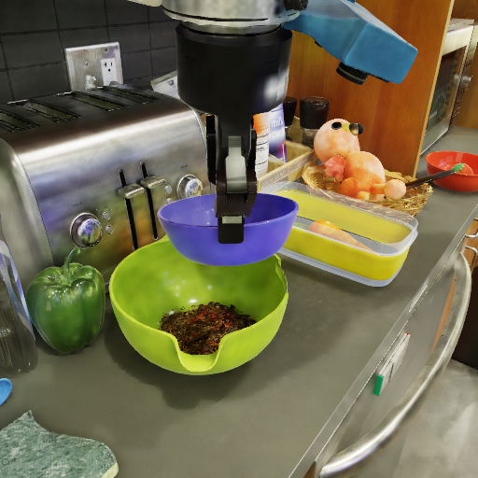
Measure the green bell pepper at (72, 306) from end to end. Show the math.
True size ≈ 9.3 cm
Endpoints: (44, 269), (95, 337)
Size in the image = √((95 - 44)² + (337 - 269)²) = 85 px
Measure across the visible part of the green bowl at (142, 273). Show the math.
True size ≈ 18.2 cm
Endpoints: (109, 292), (280, 323)
Size in the image = √((280 - 109)² + (323 - 292)²) = 174 px
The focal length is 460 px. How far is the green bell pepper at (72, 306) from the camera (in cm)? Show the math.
Depth = focal length · true size / size in the image = 460 · 9.3 / 85 = 50.3 cm
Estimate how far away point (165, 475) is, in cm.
39.4
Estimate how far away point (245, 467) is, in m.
0.40
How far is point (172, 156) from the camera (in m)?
0.63
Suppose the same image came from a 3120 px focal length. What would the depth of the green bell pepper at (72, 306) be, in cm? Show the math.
Depth = focal length · true size / size in the image = 3120 · 9.3 / 85 = 341.4 cm
